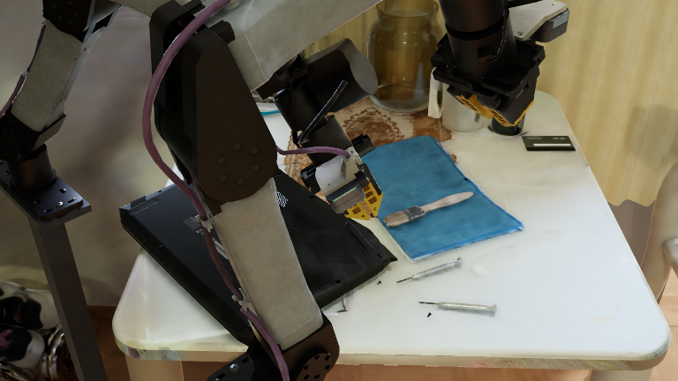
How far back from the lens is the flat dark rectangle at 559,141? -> The camera is 1.286 m from the flat dark rectangle at 559,141.
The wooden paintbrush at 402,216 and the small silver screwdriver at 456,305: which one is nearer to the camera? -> It looks like the small silver screwdriver is nearer.
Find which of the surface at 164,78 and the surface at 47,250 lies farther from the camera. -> the surface at 47,250
